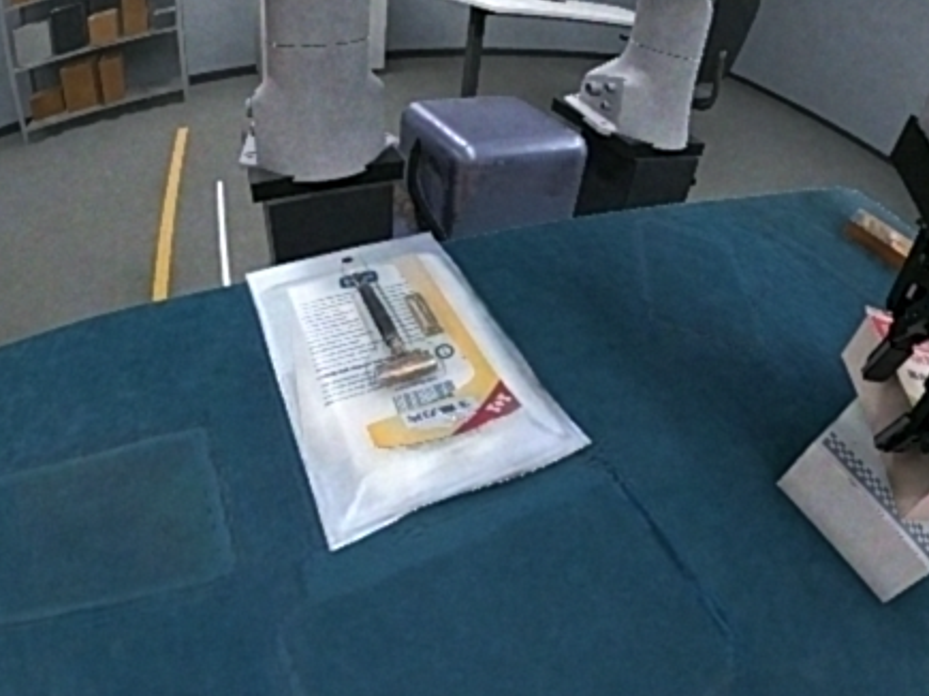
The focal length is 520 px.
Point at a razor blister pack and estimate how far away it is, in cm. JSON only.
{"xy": [389, 361], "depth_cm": 31.8}
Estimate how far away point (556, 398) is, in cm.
34.2
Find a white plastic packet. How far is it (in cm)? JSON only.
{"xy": [325, 374], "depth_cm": 32.2}
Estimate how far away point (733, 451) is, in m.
0.321
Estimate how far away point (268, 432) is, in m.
0.290
